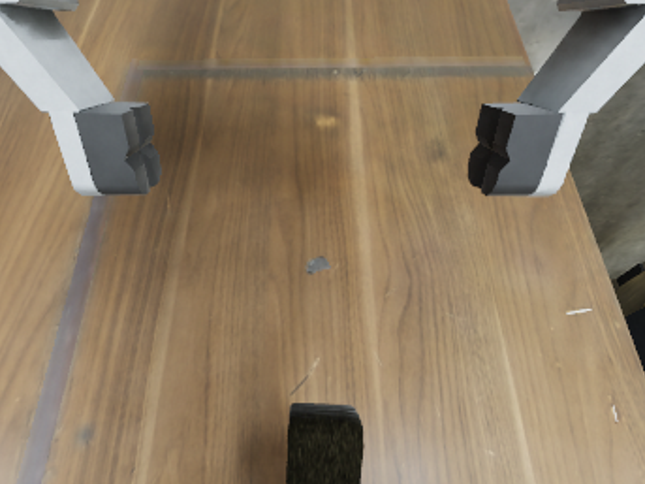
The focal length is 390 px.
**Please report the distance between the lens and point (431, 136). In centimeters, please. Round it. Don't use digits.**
forty-six centimetres

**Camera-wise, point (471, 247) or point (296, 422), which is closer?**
point (296, 422)

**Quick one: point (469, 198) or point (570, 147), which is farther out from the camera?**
point (469, 198)

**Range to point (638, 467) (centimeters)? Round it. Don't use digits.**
twenty-eight centimetres

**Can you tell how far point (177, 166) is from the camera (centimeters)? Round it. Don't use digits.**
forty-two centimetres

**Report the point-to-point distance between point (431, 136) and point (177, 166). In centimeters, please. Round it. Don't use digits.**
twenty-eight centimetres

